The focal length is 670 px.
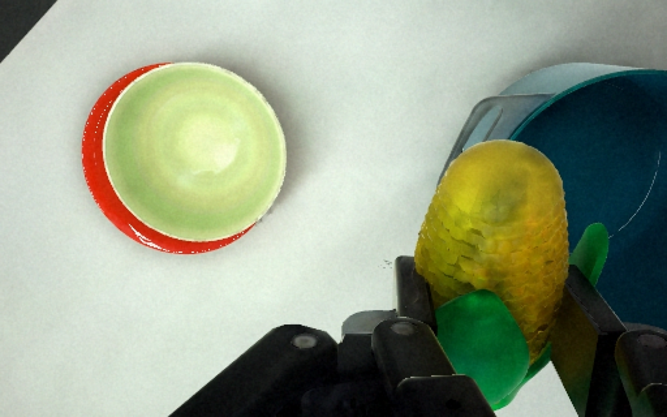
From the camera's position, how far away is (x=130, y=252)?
13.90 inches

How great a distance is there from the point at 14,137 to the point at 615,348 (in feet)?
1.006

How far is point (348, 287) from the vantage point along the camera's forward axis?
356 millimetres

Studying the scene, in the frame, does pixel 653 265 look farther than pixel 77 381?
No

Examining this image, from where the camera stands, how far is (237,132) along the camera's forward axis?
32.5 cm

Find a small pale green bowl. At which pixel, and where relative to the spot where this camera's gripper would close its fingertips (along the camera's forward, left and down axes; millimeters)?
(199, 142), offset (157, 103, -54)

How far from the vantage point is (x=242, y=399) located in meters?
0.102

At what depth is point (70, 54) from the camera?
0.323 metres

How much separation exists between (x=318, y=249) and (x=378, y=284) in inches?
1.48

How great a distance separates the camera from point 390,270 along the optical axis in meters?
0.353

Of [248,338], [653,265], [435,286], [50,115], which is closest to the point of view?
[435,286]

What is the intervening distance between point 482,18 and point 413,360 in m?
0.239

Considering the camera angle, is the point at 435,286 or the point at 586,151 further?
the point at 586,151

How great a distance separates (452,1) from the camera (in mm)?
313

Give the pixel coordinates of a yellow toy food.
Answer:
[502,322]

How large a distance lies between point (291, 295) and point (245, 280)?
0.084ft

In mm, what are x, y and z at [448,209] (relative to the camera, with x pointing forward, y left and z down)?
(141, -24, 0)

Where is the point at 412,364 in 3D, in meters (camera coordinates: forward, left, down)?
(0.112, -0.013, 0.026)

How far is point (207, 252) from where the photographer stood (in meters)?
0.352
